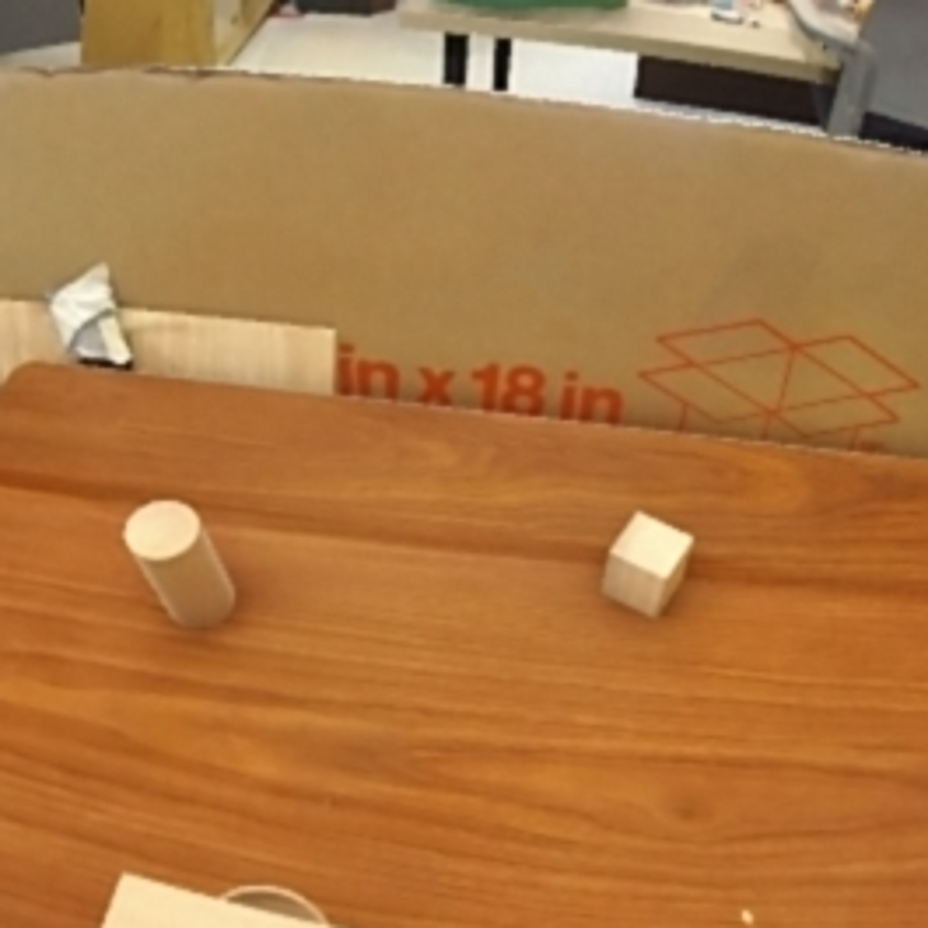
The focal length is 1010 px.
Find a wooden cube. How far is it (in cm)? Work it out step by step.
Position in the image: (642, 558)
Edges: (626, 605), (666, 525)
Apparent size = sqrt((666 - 626)^2 + (605 - 525)^2) = 89 px
Real size ≈ 4.0 cm
Depth = focal length * real size / apparent size = 1010 * 4.0 / 89 = 45.4 cm
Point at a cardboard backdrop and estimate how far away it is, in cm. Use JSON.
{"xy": [632, 330], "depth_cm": 53.1}
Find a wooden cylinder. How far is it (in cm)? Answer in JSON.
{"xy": [152, 527], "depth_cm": 39.6}
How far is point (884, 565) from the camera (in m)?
0.469
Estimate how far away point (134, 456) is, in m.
0.508
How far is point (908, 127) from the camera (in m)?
1.494
